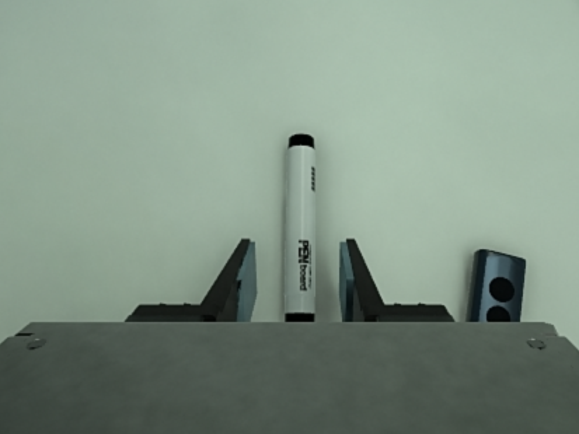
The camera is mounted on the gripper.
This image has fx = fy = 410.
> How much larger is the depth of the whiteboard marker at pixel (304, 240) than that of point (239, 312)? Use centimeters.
6
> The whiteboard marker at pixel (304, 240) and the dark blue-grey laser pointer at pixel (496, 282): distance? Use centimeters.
10
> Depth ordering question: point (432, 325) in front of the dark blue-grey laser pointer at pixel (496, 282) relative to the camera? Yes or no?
Yes
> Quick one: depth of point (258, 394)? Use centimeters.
9
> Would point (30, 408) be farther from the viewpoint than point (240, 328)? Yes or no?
No
